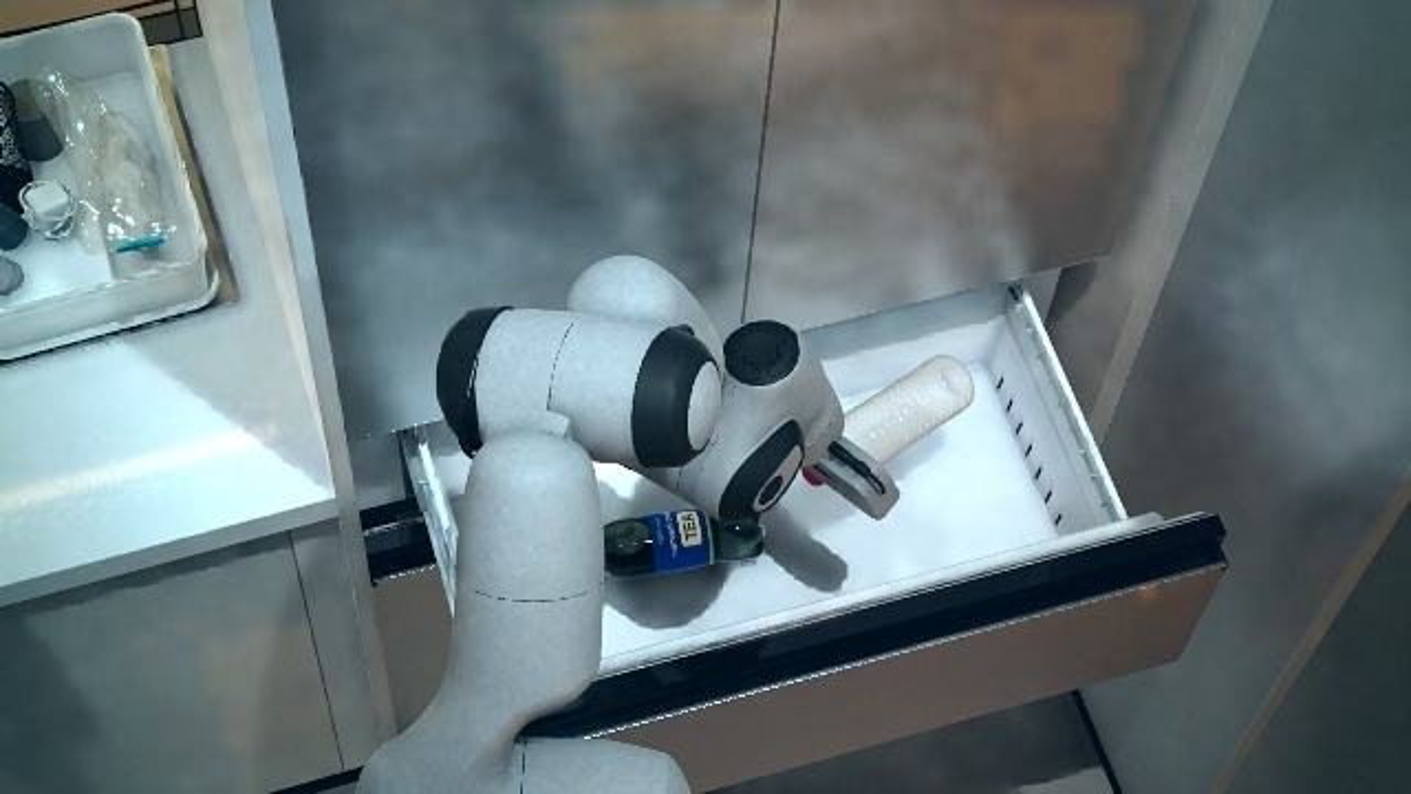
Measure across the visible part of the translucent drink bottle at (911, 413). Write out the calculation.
Actual span ≈ 6.1 cm
Opposite edges: (892, 384), (926, 434)
Span in the image = √((926 - 892)² + (434 - 384)²) = 60 px
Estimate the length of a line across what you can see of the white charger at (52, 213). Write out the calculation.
Actual span ≈ 6.0 cm
Opposite edges: (40, 181), (62, 238)
Span in the image = √((62 - 40)² + (238 - 181)²) = 61 px
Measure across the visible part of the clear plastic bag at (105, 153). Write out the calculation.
Actual span ≈ 18.6 cm
Opposite edges: (83, 81), (135, 251)
Span in the image = √((135 - 83)² + (251 - 81)²) = 178 px
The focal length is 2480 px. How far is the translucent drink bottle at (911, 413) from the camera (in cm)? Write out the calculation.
Depth = focal length × actual span / span in the image = 2480 × 6.1 / 60 = 252.1 cm
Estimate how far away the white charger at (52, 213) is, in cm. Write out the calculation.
Depth = focal length × actual span / span in the image = 2480 × 6.0 / 61 = 243.9 cm
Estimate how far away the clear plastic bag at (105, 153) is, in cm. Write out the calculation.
Depth = focal length × actual span / span in the image = 2480 × 18.6 / 178 = 259.1 cm
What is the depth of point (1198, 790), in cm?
285.6
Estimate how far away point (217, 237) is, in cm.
252.4
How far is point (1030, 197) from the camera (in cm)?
241.5
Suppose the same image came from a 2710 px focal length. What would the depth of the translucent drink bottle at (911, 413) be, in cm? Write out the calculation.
Depth = focal length × actual span / span in the image = 2710 × 6.1 / 60 = 275.5 cm
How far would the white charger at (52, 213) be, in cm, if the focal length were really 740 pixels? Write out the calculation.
Depth = focal length × actual span / span in the image = 740 × 6.0 / 61 = 72.8 cm
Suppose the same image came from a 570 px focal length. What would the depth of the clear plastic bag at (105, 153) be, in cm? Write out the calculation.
Depth = focal length × actual span / span in the image = 570 × 18.6 / 178 = 59.6 cm
